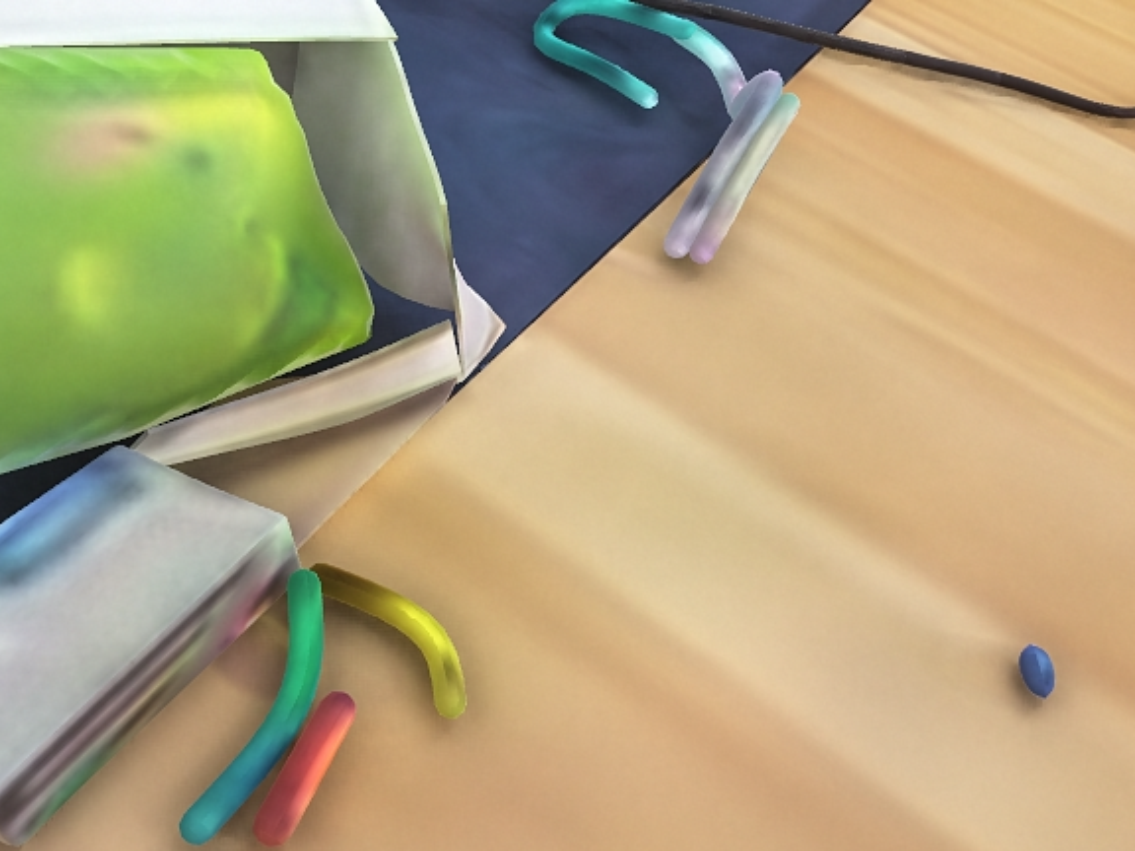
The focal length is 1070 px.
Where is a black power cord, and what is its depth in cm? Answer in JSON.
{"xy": [867, 48], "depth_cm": 37.8}
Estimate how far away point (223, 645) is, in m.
0.21
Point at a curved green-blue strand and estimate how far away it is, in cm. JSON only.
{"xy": [306, 649], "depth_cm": 20.5}
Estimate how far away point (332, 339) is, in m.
0.24
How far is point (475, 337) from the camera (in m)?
0.26
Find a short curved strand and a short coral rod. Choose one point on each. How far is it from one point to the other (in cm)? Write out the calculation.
Short curved strand: at (359, 595), depth ≈ 21.6 cm
Short coral rod: at (318, 729), depth ≈ 19.6 cm
Gap across the image ≈ 2.2 cm
Depth gap = 21.6 − 19.6 = 2.0 cm
Distance = √(gap across the image² + depth gap²) = √(2.2² + 2.0²) = 3.0 cm
